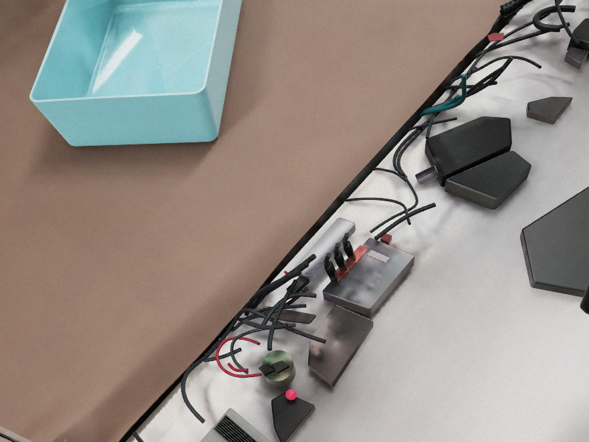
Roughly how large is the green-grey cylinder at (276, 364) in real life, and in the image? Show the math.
Real span: about 4.0 cm
Edge pixels: (268, 353), (290, 383)
Span in pixels = sqrt((290 - 268)^2 + (383 - 353)^2) = 37 px
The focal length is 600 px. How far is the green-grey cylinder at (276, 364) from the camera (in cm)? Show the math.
Distance from the camera = focal length * real span / span in pixels = 600 * 4.0 / 37 = 64.9 cm
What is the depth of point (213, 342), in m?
0.708
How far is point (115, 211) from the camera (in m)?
0.802
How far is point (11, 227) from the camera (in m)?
0.819
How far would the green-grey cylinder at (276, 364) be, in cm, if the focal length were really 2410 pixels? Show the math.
Distance from the camera = focal length * real span / span in pixels = 2410 * 4.0 / 37 = 260.5 cm
